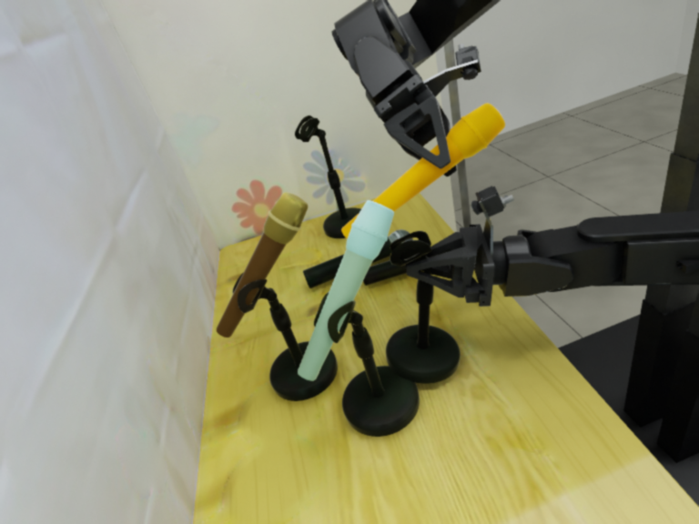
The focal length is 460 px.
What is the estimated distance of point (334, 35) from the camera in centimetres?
61.5

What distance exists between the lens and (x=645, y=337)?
90.9cm

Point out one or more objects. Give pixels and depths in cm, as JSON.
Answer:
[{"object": "teal microphone", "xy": [369, 238], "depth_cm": 50.5}, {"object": "brown microphone", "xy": [284, 220], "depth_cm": 57.3}, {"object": "yellow microphone", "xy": [475, 134], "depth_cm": 52.5}, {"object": "black microphone stand", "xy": [432, 354], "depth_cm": 66.0}]

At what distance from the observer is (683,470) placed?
3.095ft

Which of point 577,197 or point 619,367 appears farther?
point 577,197

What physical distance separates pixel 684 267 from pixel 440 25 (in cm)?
53.1

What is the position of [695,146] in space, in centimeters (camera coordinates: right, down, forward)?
(50.6, -16.8, 66.5)

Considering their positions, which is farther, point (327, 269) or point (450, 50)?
point (450, 50)

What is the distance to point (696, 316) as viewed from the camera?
30.35 inches

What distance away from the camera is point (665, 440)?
0.965 metres

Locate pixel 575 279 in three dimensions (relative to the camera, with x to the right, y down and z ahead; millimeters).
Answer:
(281, 22, 566)

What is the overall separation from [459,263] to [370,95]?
0.235 meters

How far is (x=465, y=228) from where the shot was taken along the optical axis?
0.604 metres

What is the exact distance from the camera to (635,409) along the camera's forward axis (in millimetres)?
1028

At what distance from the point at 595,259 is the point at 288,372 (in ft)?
1.503

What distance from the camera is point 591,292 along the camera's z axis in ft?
5.674

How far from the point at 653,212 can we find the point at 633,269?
5.929 ft

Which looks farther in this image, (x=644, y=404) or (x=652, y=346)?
(x=644, y=404)
